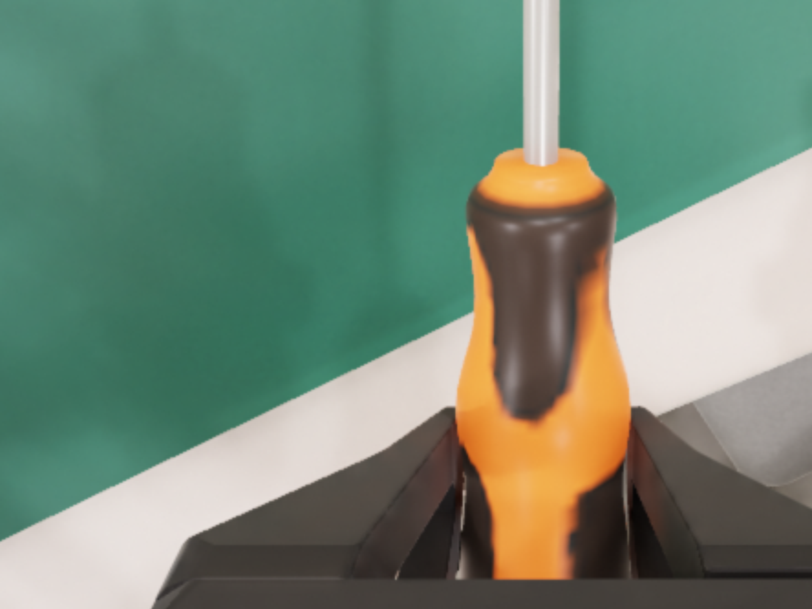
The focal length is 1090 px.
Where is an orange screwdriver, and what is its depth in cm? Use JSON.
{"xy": [571, 505], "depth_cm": 16.7}
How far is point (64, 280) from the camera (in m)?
0.247
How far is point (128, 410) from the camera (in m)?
0.262
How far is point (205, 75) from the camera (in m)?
0.227
